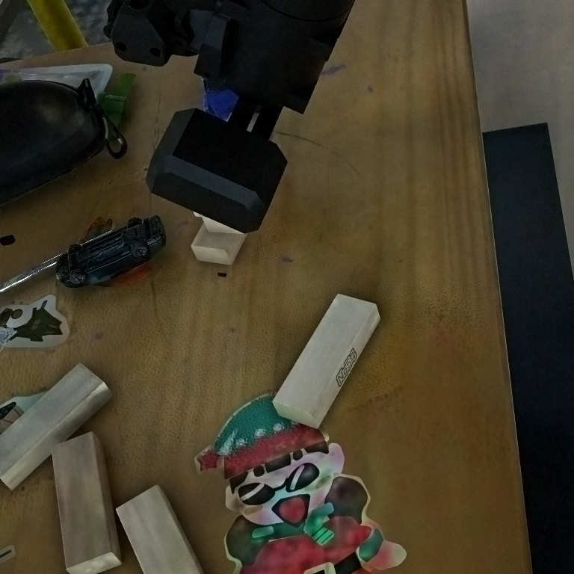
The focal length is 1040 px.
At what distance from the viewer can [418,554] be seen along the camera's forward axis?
1.583 feet

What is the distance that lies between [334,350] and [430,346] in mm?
52

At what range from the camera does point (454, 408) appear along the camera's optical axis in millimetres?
527

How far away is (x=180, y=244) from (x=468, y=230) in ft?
0.593

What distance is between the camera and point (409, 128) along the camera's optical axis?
66.7 cm

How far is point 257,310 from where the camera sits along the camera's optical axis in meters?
0.603

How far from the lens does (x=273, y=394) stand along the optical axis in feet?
1.843

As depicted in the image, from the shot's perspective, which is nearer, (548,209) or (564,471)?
(564,471)

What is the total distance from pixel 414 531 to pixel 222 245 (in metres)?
0.217

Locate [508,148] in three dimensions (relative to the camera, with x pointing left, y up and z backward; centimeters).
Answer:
(-29.6, 18.5, -138.6)

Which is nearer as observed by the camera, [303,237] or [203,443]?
[203,443]

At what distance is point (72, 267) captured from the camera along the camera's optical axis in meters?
0.640

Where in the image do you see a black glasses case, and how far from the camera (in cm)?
[63,137], 68.7 cm

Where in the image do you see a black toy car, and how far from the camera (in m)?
(96, 260), 0.638 m

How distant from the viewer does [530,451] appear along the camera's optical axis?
1097mm

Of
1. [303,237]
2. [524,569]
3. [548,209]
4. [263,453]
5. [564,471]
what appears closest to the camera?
[524,569]

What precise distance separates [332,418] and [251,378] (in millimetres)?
56

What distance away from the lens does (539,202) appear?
1311 millimetres

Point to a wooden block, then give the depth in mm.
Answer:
[358, 318], 560 mm

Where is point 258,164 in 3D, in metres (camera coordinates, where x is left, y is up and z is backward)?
(0.014, 0.060, -0.508)
